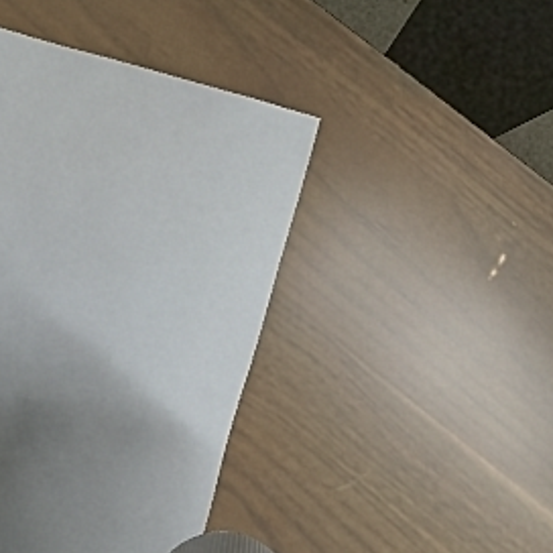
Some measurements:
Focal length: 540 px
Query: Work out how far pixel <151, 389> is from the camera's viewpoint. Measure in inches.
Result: 8.7 inches.
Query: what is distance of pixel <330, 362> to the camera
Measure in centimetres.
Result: 22.8 centimetres.
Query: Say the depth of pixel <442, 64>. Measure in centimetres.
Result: 48.2 centimetres.
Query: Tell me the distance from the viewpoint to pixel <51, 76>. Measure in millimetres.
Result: 215 millimetres.
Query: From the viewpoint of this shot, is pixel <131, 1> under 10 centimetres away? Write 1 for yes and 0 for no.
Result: 0
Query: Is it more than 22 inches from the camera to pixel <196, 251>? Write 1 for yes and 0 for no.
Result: 0
